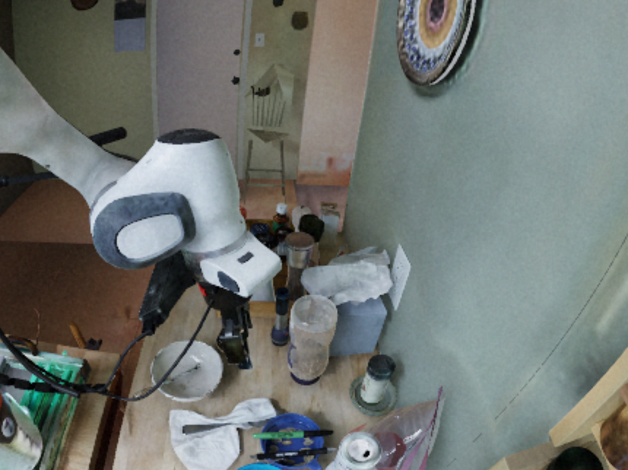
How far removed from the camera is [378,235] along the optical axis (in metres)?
0.839

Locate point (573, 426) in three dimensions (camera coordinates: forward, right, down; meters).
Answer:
(0.156, 0.148, 0.110)

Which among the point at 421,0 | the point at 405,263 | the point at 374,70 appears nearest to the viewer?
the point at 421,0

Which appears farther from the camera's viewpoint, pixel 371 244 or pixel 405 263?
pixel 371 244

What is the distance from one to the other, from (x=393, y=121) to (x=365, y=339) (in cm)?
46.3

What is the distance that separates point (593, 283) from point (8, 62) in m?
0.555

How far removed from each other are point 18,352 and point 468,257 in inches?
23.74

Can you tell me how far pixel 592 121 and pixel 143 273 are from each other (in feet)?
7.891

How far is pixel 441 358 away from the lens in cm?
52.3

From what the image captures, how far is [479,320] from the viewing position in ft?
1.414

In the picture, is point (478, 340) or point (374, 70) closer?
point (478, 340)

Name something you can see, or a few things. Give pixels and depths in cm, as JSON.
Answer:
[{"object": "crumpled white tissue", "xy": [341, 279], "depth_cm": 69.1}, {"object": "clear plastic container", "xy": [308, 333], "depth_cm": 60.3}]

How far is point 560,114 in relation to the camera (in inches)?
11.32

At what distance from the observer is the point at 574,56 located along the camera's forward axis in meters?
0.255

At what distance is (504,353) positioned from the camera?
37.3 cm

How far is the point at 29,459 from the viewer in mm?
437

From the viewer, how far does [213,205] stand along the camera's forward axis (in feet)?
1.263

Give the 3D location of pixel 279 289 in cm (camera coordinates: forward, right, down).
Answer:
(72.2, -6.7, 10.8)
